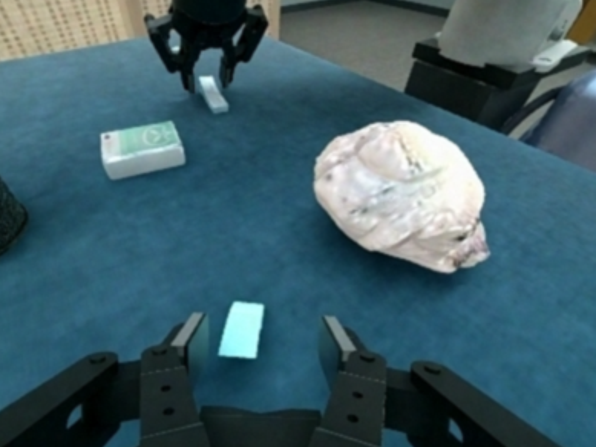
Q: So how far away from us is the pale pink lumpy mass near <432, 204> in this picture?
A: Roughly 18.5 centimeters
Q: Given pixel <130, 161> and pixel <394, 132>, return the one farther from the camera.
A: Pixel <130, 161>
Q: Out of pixel <403, 140> and pixel <129, 383>, which is closer in?
A: Pixel <129, 383>
Q: Find the distance between pixel <487, 2> and the camera.
A: Roughly 47.3 centimeters
